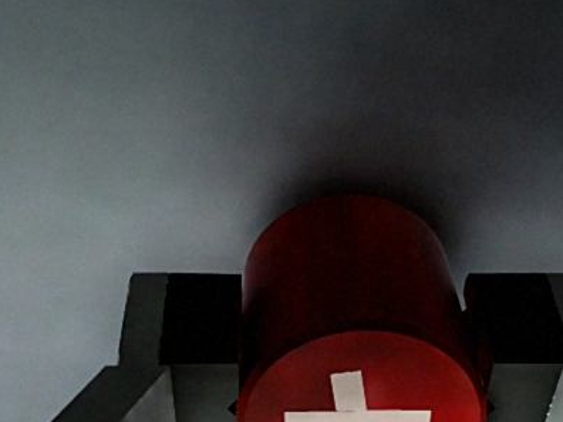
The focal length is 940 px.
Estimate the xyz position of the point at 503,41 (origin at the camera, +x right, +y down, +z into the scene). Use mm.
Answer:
(31, -23, 129)

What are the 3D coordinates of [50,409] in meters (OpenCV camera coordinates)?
(-0.040, 0.034, 0.162)

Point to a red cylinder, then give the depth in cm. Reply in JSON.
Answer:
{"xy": [387, 347], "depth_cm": 11.0}

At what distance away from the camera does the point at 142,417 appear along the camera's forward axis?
108 mm

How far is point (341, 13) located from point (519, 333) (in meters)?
0.05

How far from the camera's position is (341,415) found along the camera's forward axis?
115 millimetres

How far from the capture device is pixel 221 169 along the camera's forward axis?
0.14 m

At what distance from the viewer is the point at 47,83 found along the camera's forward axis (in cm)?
13.1

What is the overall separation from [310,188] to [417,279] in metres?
0.03

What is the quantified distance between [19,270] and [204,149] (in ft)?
0.12

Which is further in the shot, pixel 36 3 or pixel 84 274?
pixel 84 274

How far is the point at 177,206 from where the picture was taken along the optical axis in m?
0.14

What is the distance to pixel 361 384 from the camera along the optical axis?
0.11 meters

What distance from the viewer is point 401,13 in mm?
127

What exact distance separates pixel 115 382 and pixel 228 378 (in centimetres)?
1.4

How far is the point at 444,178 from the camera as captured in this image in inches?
5.50

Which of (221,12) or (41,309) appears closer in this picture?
(221,12)
